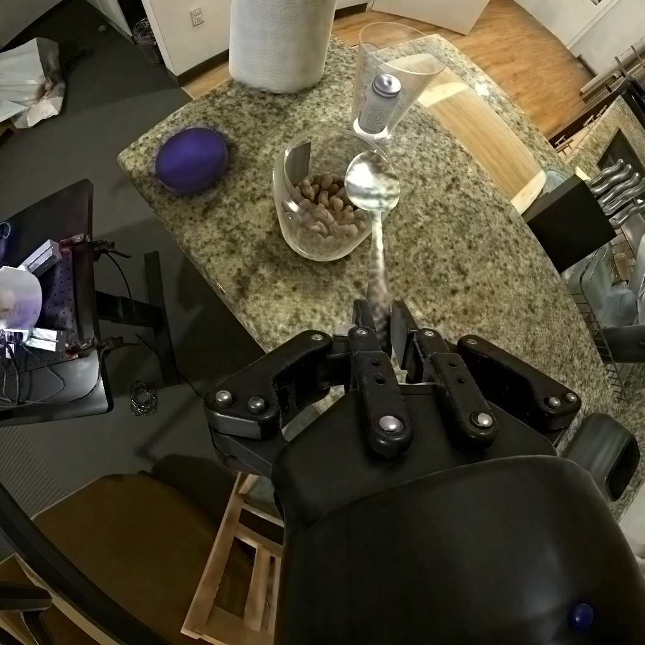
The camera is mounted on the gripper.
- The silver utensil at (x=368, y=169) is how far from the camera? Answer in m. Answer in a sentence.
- The camera is separated from the silver utensil at (x=368, y=169) by 0.225 m.
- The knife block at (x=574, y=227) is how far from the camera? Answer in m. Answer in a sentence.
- The camera is separated from the knife block at (x=574, y=227) by 0.461 m.
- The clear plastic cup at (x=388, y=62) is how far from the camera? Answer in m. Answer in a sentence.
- The camera is separated from the clear plastic cup at (x=388, y=62) by 0.339 m.
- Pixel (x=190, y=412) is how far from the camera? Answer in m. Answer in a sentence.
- The camera is separated from pixel (x=190, y=412) by 1.299 m.
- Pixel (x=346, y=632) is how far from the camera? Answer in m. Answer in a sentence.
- The camera is separated from pixel (x=346, y=632) by 0.026 m.
